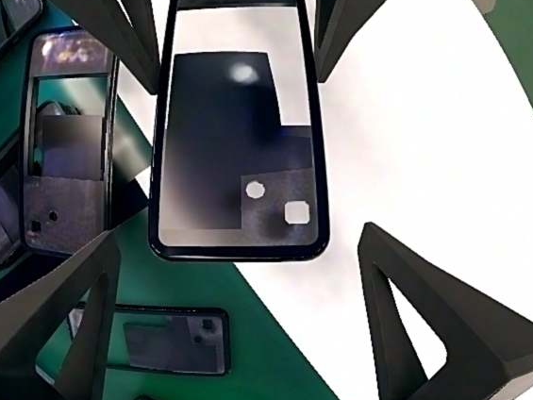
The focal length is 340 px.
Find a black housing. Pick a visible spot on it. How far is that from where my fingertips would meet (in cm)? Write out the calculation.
Where the fingertips would meet: at (238, 240), depth ≈ 12.0 cm
Black housing: at (238, 108), depth ≈ 14.2 cm
Ahead = object depth − fingertip depth = 14.2 − 12.0 = 2.2 cm
Right of the fingertips ≈ 0.0 cm
Down from the fingertips ≈ -5.2 cm
Total distance = √(ahead² + right² + down²) = √(2.2² + 0.0² + (-5.2)²) = 5.6 cm
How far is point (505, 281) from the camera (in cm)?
26.6
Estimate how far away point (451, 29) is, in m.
0.240
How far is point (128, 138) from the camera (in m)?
0.273
